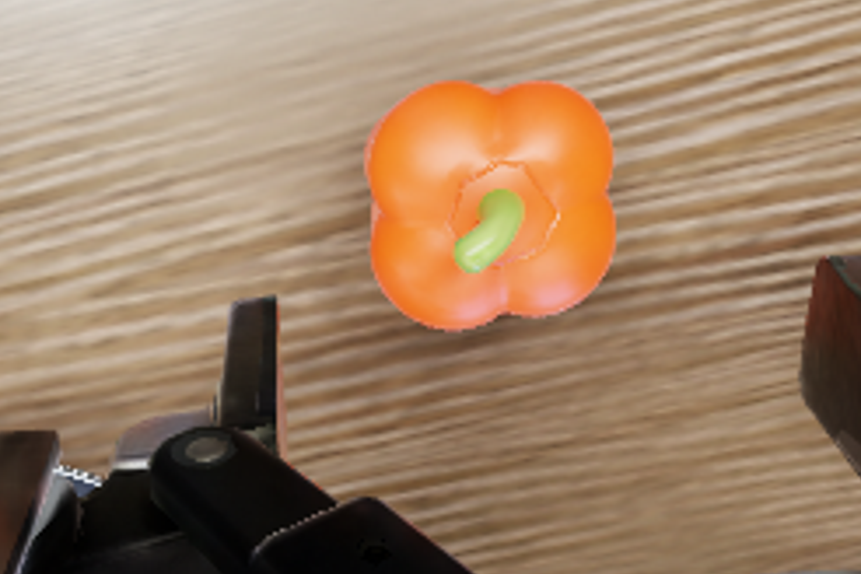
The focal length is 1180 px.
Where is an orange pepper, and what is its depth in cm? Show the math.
Position in the image: (439, 169)
Edge pixels: (371, 208), (608, 197)
Size in pixels = sqrt((608 - 371)^2 + (208 - 197)^2) = 237 px
True size: about 4.3 cm
Distance from the camera = focal length * true size / size in pixels = 1180 * 4.3 / 237 = 21.4 cm
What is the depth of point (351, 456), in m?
0.275
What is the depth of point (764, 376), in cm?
27.2
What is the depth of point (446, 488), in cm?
27.7
